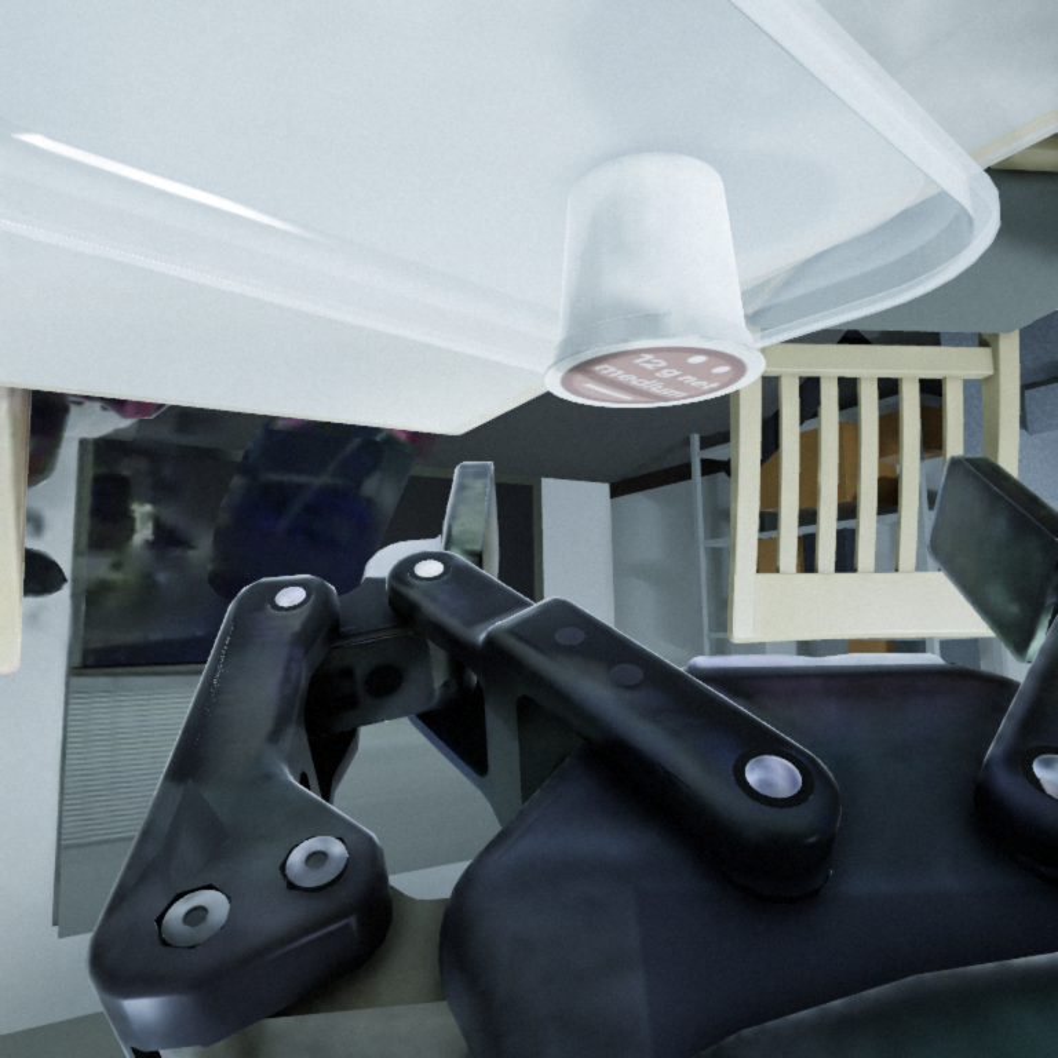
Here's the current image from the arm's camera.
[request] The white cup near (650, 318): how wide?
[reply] ~3.9 centimeters
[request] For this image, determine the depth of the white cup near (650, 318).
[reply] ~16.0 centimeters
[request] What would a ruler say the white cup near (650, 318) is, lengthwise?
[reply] ~5.8 centimeters
